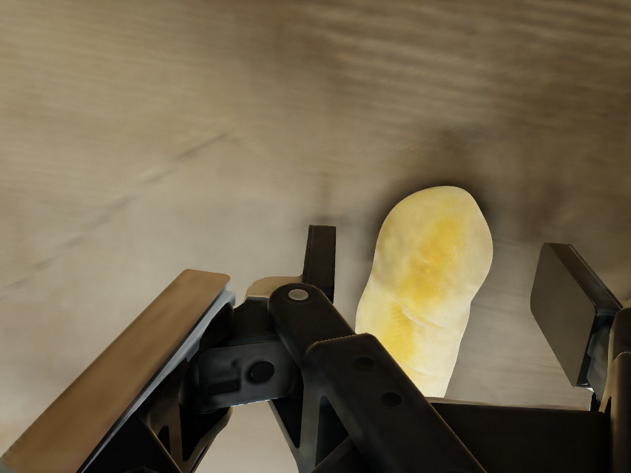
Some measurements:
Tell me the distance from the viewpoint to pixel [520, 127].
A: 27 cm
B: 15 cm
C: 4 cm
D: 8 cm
B: 15 cm
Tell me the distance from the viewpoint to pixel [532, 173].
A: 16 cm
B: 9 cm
A: 16 cm
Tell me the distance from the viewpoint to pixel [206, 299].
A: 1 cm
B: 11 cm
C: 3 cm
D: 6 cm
B: 11 cm
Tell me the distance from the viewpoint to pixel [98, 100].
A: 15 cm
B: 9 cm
A: 15 cm
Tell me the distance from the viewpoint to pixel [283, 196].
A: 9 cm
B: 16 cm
B: 16 cm
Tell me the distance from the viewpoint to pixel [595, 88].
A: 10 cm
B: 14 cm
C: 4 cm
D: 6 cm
B: 14 cm
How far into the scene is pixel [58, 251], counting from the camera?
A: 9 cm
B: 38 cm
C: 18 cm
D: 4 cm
C: 18 cm
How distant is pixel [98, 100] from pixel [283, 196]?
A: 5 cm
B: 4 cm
A: 5 cm
